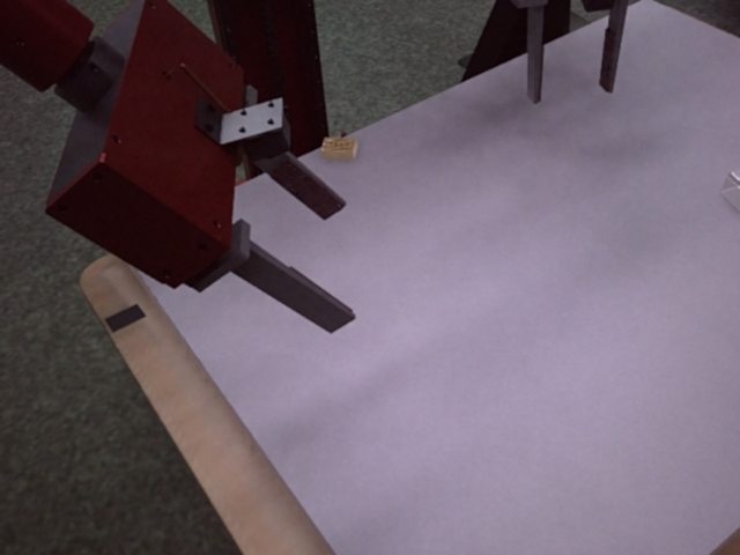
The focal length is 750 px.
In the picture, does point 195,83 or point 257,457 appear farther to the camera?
point 257,457

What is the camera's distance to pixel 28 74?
1.150 ft

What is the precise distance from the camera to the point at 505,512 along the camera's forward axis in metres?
0.48

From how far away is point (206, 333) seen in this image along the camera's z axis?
1.978 feet

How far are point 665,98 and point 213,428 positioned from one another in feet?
1.89

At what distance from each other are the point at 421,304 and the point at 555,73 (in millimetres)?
376

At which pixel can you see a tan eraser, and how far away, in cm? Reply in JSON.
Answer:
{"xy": [331, 149], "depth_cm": 74.5}

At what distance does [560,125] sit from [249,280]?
1.549 feet

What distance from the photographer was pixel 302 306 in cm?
43.3

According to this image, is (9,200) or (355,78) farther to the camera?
(355,78)

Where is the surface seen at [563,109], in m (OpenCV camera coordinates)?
(0.205, -0.178, 0.789)

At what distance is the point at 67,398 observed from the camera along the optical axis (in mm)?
1384

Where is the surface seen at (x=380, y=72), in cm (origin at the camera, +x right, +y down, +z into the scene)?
(3.1, -57.7, 210.1)

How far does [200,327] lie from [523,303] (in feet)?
0.86

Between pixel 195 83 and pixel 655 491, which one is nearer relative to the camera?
pixel 195 83

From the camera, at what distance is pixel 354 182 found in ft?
2.38

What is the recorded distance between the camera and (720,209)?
2.198ft

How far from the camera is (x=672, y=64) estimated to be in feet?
2.75
